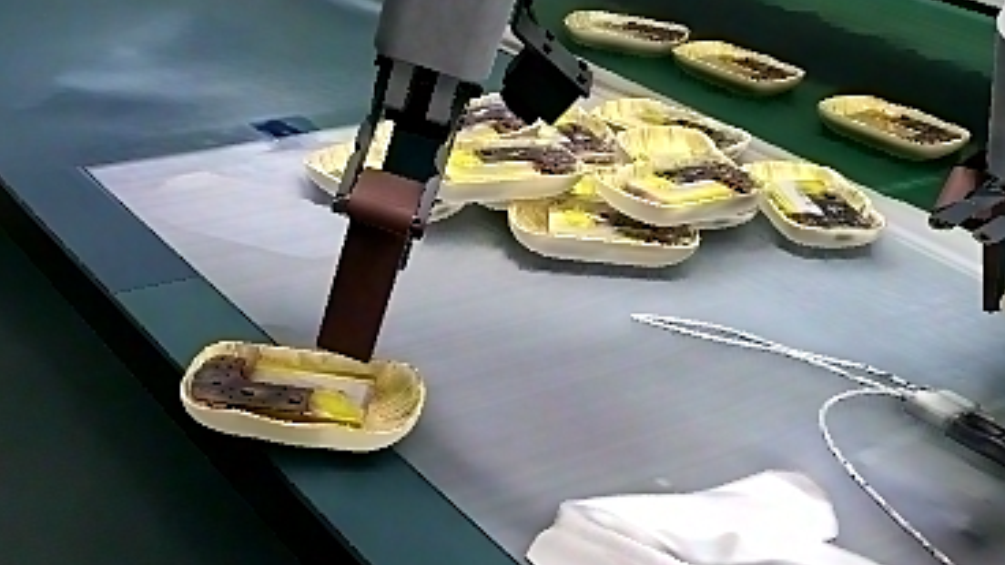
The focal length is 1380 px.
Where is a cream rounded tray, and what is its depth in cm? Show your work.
Pixel: (266, 402)
Edges: (180, 382), (420, 412)
Apparent span = sqrt((420 - 180)**2 + (412 - 382)**2) = 242 px
Actual span ~ 9.8 cm
Depth = focal length * actual span / apparent span = 1380 * 9.8 / 242 = 55.9 cm
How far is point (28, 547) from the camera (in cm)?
172.5
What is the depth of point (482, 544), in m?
0.506
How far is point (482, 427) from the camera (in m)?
0.574
